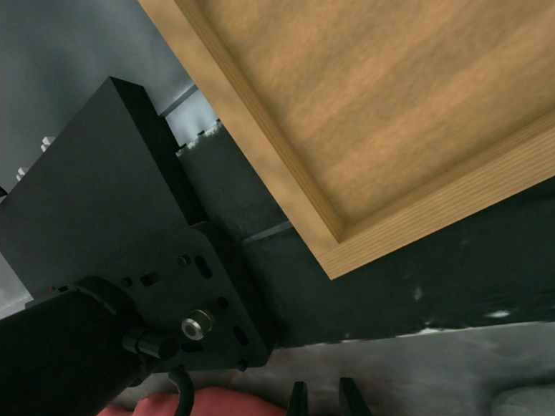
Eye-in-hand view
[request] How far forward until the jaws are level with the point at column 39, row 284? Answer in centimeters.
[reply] Still 5.5 cm.
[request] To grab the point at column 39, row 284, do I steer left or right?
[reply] Left, judging by the image.
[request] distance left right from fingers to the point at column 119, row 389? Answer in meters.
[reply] 0.102 m left or so.
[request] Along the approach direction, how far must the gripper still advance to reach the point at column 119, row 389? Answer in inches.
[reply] Estimated 0.4 in.
